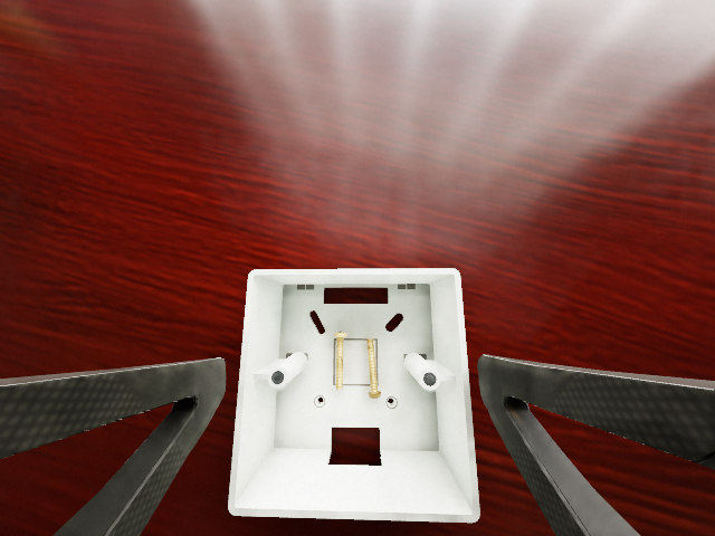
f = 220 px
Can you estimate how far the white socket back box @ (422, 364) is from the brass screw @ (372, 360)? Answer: It comes to 27 mm.
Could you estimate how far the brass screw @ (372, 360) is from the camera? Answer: Somewhere near 109 mm.
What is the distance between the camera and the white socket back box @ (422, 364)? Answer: The camera is 92 mm from the white socket back box @ (422, 364).
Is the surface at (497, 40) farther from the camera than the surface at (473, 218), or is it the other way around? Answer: The surface at (497, 40), it's more distant.
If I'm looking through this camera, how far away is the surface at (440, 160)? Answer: The surface at (440, 160) sits about 135 mm away.
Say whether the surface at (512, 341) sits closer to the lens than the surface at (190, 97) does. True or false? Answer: true
